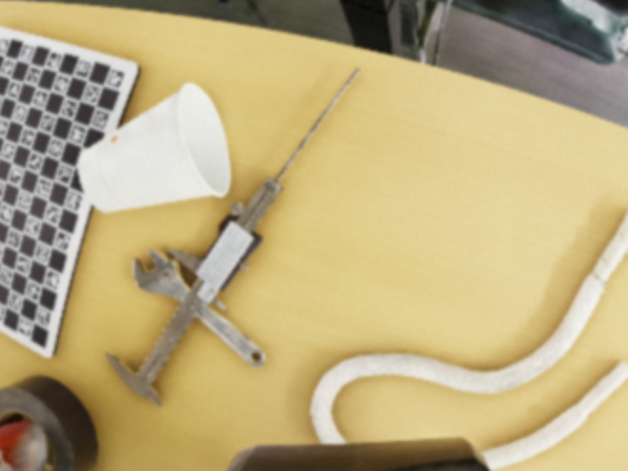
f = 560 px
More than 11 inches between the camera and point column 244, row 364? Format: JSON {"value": true}
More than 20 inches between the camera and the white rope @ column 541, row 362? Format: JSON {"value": false}
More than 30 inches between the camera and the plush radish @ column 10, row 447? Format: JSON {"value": false}
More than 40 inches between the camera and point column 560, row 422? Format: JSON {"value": false}
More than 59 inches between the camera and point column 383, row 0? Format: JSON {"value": false}
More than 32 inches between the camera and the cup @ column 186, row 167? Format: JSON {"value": false}
